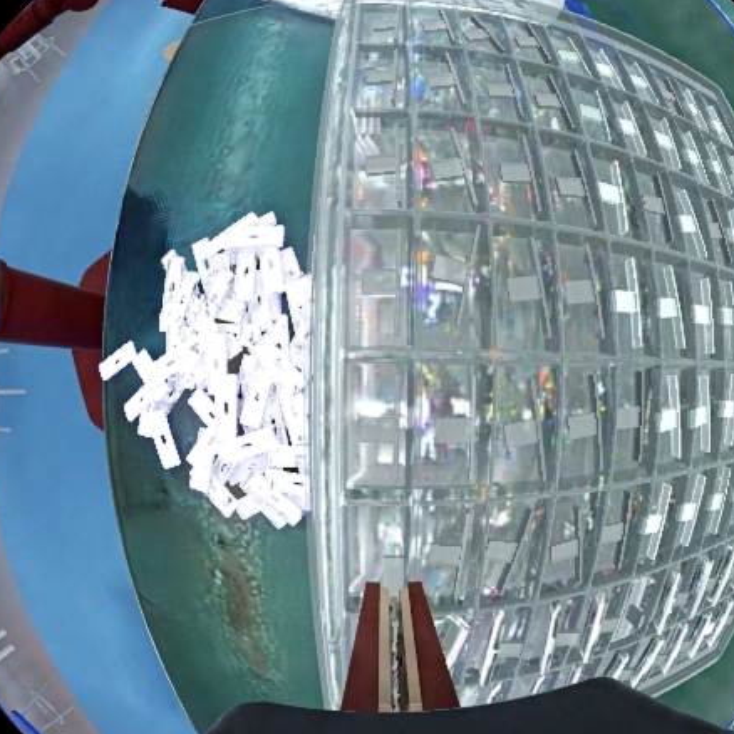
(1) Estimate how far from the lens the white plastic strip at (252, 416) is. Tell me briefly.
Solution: Maybe 7.3 inches.
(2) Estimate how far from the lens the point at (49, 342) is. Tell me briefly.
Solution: Maybe 18.5 inches.
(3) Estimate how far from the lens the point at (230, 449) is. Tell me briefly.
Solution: Maybe 7.0 inches.
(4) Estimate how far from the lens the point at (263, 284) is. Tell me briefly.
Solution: Maybe 7.4 inches.
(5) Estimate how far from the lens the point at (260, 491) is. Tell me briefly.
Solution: Maybe 7.2 inches.
